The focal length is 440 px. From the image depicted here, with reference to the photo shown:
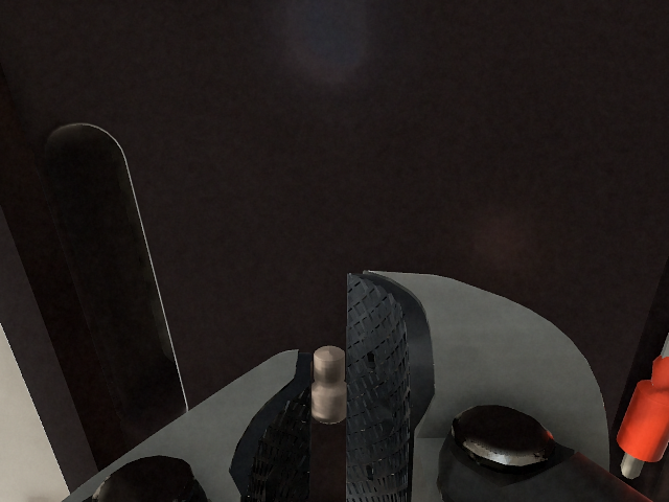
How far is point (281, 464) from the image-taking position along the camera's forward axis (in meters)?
0.07

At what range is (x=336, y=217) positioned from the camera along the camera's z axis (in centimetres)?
11.6

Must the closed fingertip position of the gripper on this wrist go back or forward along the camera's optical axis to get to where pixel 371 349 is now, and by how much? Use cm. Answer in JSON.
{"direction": "back", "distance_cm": 3.1}

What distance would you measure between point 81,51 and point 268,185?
2.01 inches

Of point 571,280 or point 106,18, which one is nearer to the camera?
point 106,18

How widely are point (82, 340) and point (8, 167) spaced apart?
0.05 meters

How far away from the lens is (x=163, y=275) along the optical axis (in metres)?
0.12

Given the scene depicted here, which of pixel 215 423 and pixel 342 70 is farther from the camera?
pixel 342 70

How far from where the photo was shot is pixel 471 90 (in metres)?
0.10

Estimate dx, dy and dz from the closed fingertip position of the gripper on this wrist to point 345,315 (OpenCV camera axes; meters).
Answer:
(0.004, -0.007, 0.035)

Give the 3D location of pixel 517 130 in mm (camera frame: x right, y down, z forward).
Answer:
(44, -29, 107)

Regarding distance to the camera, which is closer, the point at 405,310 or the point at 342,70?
the point at 405,310

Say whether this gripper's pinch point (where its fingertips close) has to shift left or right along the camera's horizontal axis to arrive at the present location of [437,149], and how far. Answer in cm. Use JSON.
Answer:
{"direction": "right", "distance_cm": 2.6}

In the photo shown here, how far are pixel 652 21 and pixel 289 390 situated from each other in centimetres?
11.1

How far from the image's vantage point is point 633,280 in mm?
123

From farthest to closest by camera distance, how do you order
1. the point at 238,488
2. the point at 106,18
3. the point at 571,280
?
the point at 571,280
the point at 106,18
the point at 238,488

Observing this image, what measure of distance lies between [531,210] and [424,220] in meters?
0.03

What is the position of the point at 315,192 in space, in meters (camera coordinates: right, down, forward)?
(-0.005, -0.015, 0.113)

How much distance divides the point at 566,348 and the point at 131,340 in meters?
0.14

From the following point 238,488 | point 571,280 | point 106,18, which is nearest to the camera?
point 238,488

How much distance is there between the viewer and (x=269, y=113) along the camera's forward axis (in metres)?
0.11

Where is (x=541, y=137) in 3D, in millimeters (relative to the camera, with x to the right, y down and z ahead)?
(51, -28, 108)

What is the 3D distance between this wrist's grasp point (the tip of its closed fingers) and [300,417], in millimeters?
25

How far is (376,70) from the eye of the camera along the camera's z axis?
0.336 feet

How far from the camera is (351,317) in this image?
0.214 feet

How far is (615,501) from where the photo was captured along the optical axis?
28 mm

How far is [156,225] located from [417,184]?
2.71 inches
